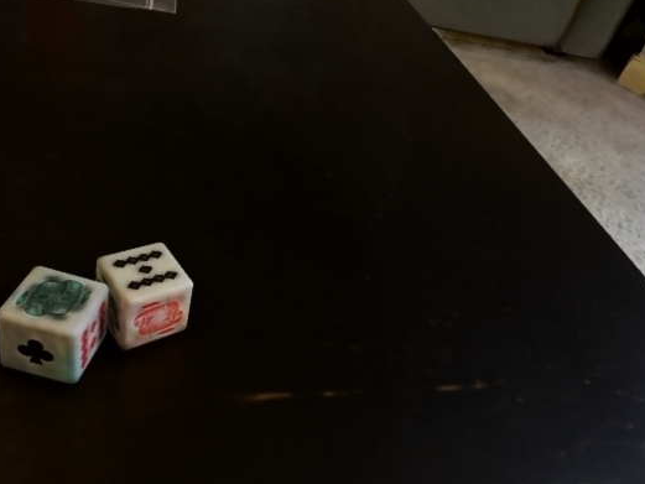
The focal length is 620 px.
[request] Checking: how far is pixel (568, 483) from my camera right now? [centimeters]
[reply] 14.3 cm
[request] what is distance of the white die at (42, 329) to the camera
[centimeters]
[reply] 12.2 cm
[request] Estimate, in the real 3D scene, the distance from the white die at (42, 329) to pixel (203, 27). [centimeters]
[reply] 21.2 cm
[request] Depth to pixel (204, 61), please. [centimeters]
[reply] 26.9 cm
